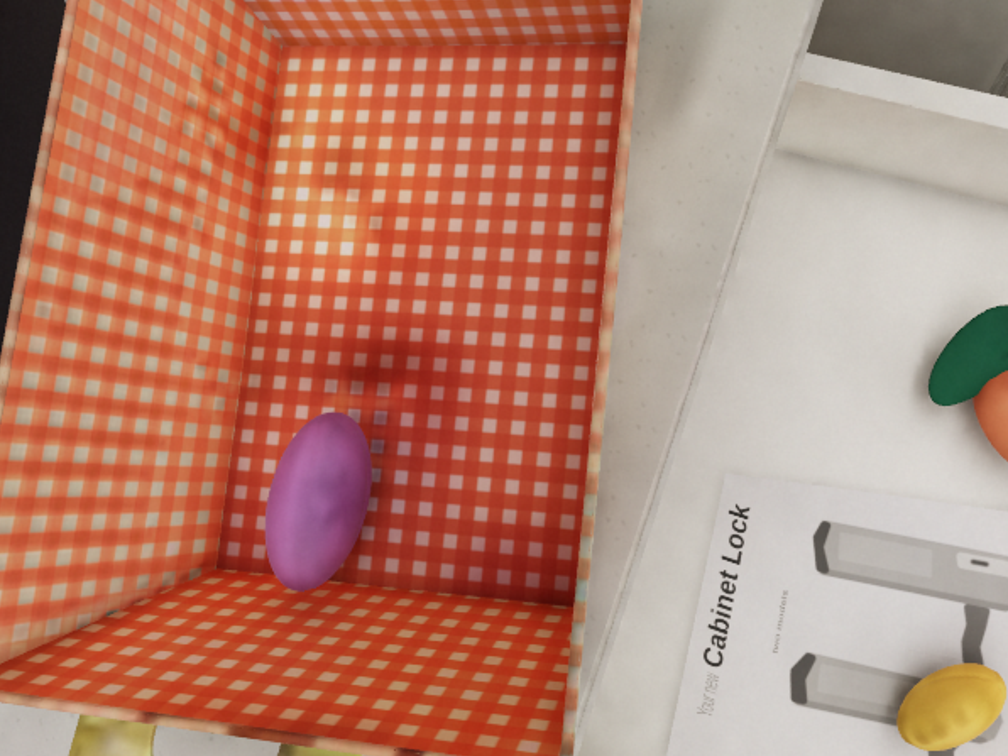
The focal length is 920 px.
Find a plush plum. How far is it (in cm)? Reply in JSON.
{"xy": [308, 476], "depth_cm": 29.7}
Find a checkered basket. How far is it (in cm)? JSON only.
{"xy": [406, 95], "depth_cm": 36.1}
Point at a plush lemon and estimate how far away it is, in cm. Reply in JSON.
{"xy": [963, 712], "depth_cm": 40.3}
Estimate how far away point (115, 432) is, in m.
0.301
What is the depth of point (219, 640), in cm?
28.7
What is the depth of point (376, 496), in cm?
34.2
